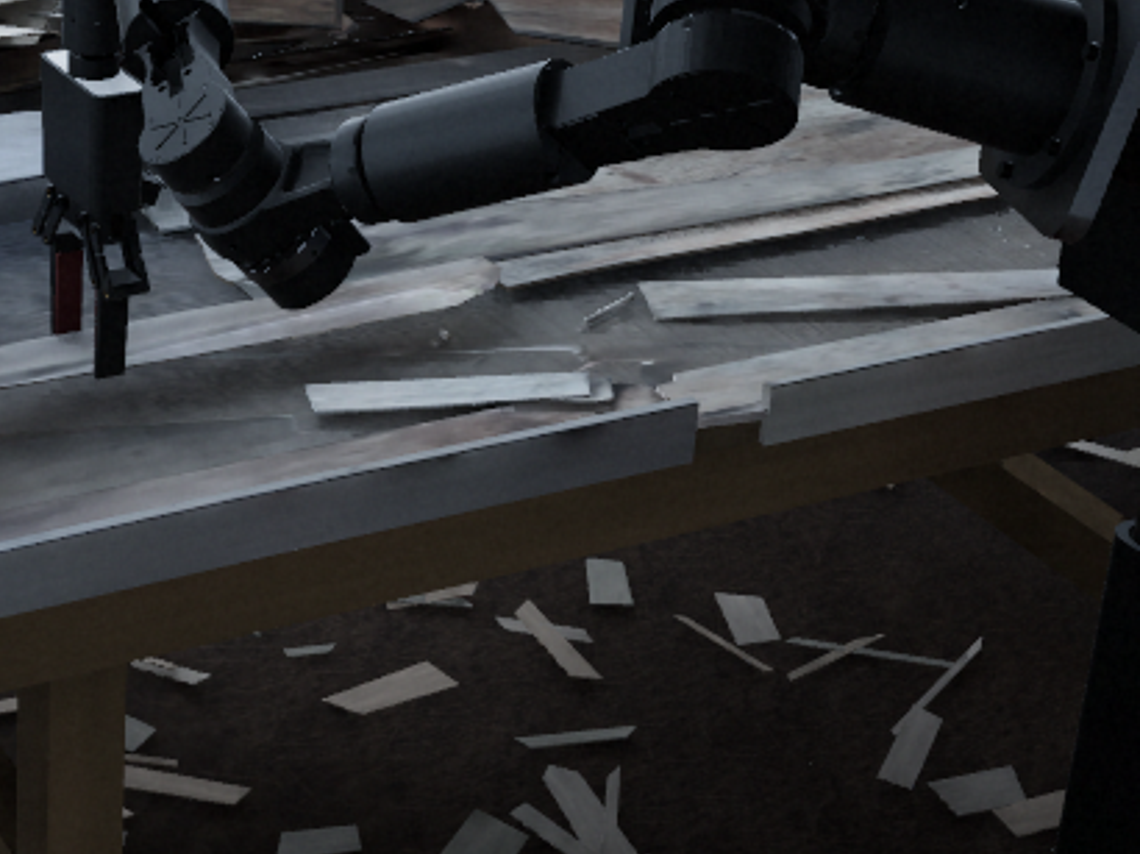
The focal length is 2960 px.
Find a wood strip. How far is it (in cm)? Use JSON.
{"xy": [212, 326], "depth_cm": 225.0}
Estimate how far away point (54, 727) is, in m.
2.120
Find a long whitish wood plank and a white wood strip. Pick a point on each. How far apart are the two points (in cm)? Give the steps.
Long whitish wood plank: pixel (9, 140), depth: about 250.8 cm
White wood strip: pixel (407, 396), depth: about 220.0 cm
Offset across the image: about 38.0 cm
Depth offset = 250.8 - 220.0 = 30.8 cm
Straight-line distance = sqrt(offset across the image^2 + depth offset^2) = sqrt(38.0^2 + 30.8^2) = 48.9 cm
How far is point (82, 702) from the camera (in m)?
2.122
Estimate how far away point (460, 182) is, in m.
1.708
